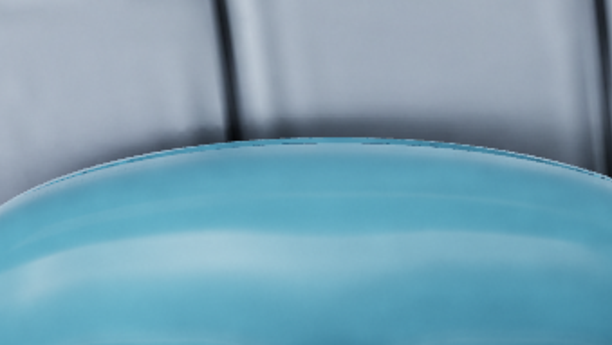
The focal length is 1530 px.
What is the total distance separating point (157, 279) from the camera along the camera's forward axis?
0.473ft

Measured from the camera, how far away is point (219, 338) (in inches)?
5.74

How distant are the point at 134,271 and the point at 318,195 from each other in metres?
0.019

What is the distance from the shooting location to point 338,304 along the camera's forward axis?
14.4 cm

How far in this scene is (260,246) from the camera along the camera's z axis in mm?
143

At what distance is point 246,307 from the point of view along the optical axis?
14.5 centimetres

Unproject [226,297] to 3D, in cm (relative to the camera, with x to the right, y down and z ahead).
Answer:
(-0.8, 1.2, 14.4)

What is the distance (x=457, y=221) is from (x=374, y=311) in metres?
0.012

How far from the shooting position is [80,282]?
0.145 metres

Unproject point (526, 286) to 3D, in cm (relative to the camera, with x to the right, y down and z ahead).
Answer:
(2.1, 1.1, 14.5)

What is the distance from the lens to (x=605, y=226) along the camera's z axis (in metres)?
0.145

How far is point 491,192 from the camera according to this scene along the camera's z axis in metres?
0.145

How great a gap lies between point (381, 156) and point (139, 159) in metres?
0.024

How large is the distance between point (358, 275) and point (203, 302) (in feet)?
0.049

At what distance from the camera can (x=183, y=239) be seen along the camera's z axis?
14.4 cm

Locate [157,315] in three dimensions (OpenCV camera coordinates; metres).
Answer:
(-0.014, 0.014, 0.145)
